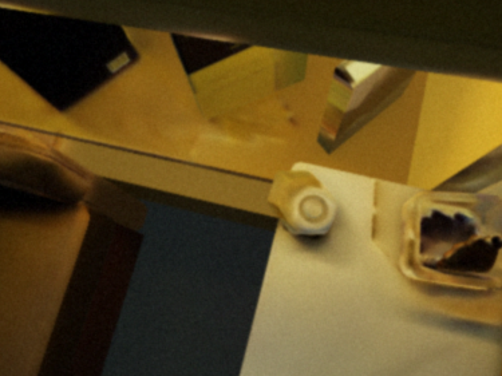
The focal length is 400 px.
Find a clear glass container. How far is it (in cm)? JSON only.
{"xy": [470, 241], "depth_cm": 40.9}
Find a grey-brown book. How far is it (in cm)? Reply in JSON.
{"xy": [387, 83], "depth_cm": 49.5}
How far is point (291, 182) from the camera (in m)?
0.47
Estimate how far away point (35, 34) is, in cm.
54.9
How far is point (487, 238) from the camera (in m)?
0.41
